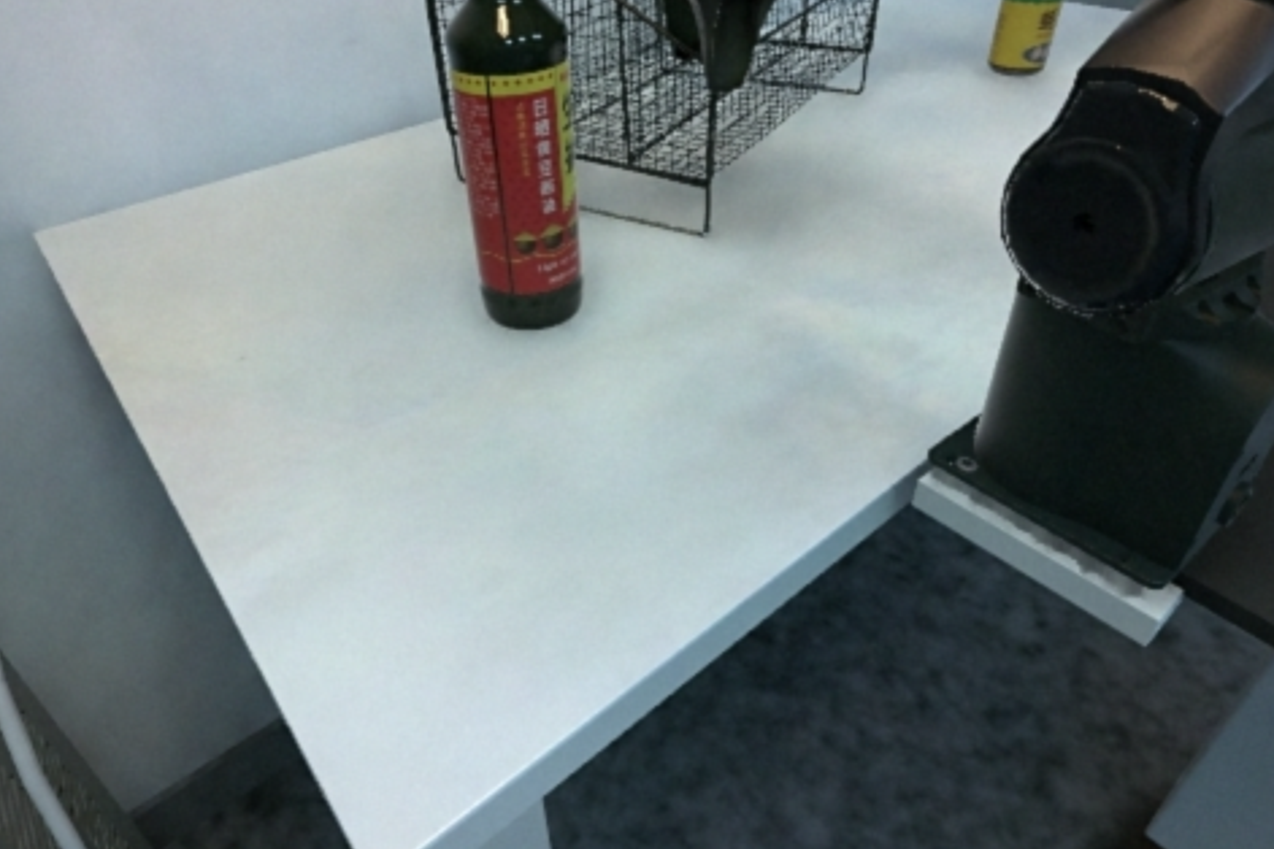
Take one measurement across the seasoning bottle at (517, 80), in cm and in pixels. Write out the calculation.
Real size ≈ 5.9 cm
Endpoints: (452, 84), (570, 77)
Size in pixels = sqrt((570 - 452)^2 + (84 - 77)^2) = 118 px
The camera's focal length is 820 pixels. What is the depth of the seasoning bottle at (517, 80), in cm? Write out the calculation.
Distance = focal length * real size / size in pixels = 820 * 5.9 / 118 = 41.0 cm
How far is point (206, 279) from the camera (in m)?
0.555
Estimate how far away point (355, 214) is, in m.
0.630
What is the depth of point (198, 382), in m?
0.457
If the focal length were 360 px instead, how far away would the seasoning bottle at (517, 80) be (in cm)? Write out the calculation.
Distance = focal length * real size / size in pixels = 360 * 5.9 / 118 = 18.0 cm
